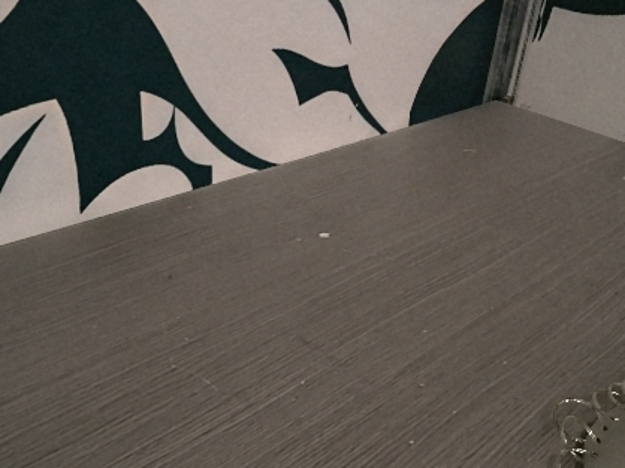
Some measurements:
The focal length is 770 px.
depth at the surface at column 390, row 356 = 0.404 metres
lens-to-surface at column 48, row 462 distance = 0.312 metres
d(the surface at column 531, row 307, the surface at column 473, row 395) = 0.105 metres
farther target (the surface at column 473, row 395, the surface at column 531, row 307) = the surface at column 531, row 307
the surface at column 390, row 356 → the surface at column 322, row 380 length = 0.045 metres
camera depth of the surface at column 72, row 266 = 0.458 metres
distance the surface at column 352, row 223 to the surface at column 48, row 462 = 0.289 metres
depth to the surface at column 352, row 223 = 0.546 metres
